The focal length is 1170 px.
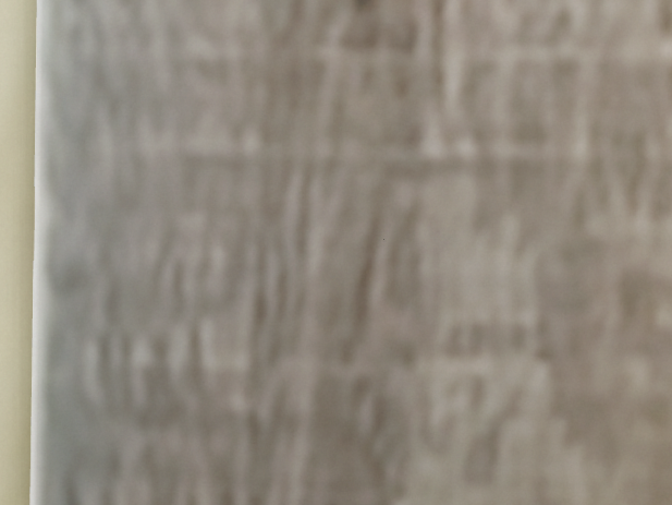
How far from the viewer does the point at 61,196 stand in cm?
11.4

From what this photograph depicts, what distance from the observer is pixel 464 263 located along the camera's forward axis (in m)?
0.11

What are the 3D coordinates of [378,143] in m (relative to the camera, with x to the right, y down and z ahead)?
(0.004, -0.010, 0.112)

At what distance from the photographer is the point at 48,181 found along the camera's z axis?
0.11 metres

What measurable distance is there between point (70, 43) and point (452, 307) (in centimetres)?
4.5

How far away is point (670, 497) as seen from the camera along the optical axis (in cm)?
10.9

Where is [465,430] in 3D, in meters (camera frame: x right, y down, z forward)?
(0.012, 0.017, 0.111)

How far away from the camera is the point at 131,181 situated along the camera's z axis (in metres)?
0.11

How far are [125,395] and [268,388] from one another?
0.55 inches

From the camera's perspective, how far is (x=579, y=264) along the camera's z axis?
4.36 inches

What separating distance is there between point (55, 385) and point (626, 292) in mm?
55

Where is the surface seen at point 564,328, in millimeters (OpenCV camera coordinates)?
(22, 7, 110)

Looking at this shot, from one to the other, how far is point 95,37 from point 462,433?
52 millimetres

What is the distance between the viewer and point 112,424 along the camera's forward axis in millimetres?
112

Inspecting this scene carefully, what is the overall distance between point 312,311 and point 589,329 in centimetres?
2.6

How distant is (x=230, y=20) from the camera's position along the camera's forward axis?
11.4cm

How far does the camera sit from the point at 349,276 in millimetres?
112

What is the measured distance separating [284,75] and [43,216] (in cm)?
2.7
